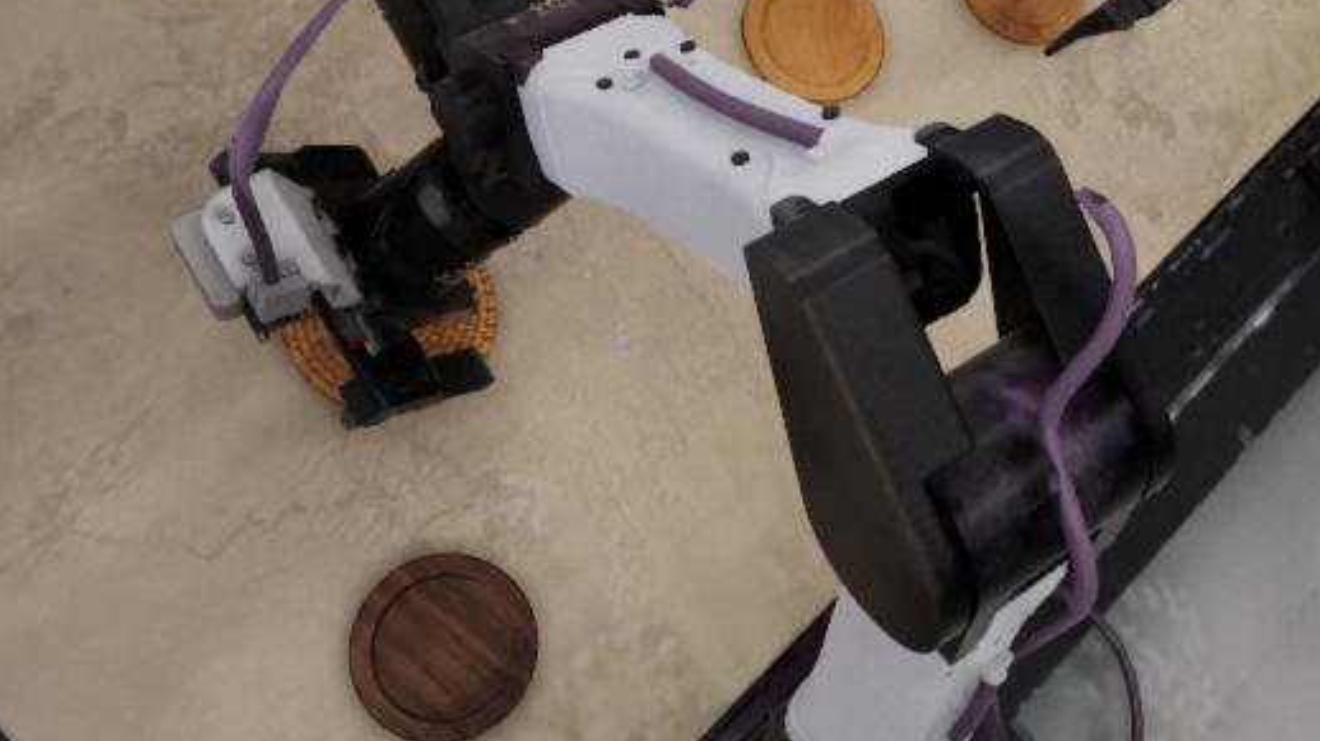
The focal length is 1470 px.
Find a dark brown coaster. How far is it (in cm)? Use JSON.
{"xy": [470, 670], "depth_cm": 71.6}
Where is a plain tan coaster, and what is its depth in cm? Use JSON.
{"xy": [798, 29], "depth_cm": 88.8}
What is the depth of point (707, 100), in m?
0.460
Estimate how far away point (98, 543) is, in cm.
68.7
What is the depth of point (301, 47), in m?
0.545
